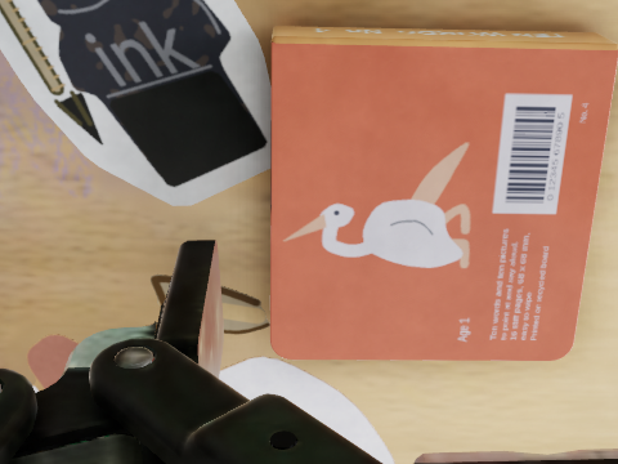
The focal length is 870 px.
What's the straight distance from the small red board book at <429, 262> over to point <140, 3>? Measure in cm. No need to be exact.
8 cm

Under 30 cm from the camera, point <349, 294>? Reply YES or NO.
YES

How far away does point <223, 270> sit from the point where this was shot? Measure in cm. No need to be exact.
21 cm

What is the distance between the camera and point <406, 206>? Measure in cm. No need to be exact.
18 cm

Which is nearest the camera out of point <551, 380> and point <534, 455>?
point <534, 455>

